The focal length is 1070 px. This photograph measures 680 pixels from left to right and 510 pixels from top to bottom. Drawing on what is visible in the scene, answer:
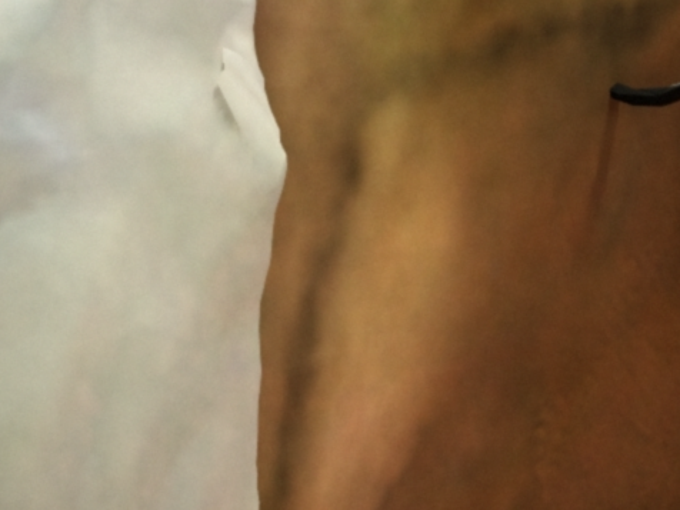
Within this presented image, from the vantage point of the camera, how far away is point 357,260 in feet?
0.878

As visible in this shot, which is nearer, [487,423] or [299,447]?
[299,447]

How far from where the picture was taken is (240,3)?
8.62 inches

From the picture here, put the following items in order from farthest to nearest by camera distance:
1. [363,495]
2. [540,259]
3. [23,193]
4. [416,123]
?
[540,259] > [363,495] > [416,123] > [23,193]

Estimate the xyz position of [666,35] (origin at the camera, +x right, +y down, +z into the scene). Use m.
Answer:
(0.100, -0.067, 0.325)

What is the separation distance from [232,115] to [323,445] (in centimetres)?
9.8

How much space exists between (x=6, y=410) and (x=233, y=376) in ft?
0.188

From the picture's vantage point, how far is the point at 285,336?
259mm

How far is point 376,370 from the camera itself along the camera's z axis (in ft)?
0.924

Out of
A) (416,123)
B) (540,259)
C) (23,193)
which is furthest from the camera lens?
(540,259)

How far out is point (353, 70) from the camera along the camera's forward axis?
9.90 inches

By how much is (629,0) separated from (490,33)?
58 mm

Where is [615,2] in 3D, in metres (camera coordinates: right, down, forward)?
(0.079, -0.073, 0.306)

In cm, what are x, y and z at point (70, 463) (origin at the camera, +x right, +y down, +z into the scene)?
(-5.1, 4.0, 20.2)

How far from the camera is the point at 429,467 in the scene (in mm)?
305

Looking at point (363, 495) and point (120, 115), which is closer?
point (120, 115)

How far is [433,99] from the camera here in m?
0.270

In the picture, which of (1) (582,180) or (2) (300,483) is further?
(1) (582,180)

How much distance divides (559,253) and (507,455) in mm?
64

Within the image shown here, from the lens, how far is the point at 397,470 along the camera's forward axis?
297 mm

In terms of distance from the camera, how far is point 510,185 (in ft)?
0.974

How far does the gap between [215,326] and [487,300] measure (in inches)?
4.04

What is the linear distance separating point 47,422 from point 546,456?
19.1 centimetres
